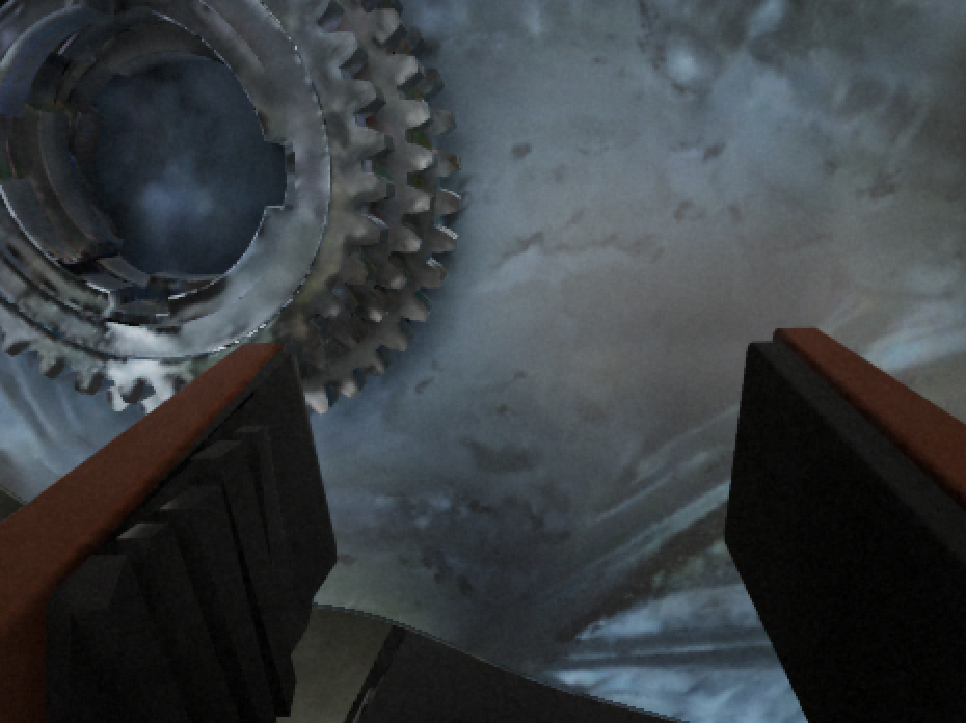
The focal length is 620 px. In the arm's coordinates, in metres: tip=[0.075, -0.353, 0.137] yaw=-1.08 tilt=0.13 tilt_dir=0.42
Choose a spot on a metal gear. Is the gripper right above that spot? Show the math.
Metal gear: pixel (285, 61)
Going straight down, the gripper lands at: (522, 317)
Offset right in the picture ≈ -0.036 m
Offset up in the picture ≈ 0.049 m
Picture right, in the arm's axes = (cos(yaw), sin(yaw)) = (cos(-1.08), sin(-1.08)) = (0.471, -0.882)
Picture up, in the arm's axes = (-sin(yaw), cos(yaw)) = (0.882, 0.471)
Move = offset right × picture right + offset up × picture up = -0.036 × (0.471, -0.882) + 0.049 × (0.882, 0.471) = (0.026, 0.055) m
New position = tip + move = (0.075, -0.353) + (0.026, 0.055) = (0.101, -0.298) m
Length of the move = √(0.026² + 0.055²) = 0.061 m
Lined up (within 0.02 m)? 0.061 ≥ 0.02, so no
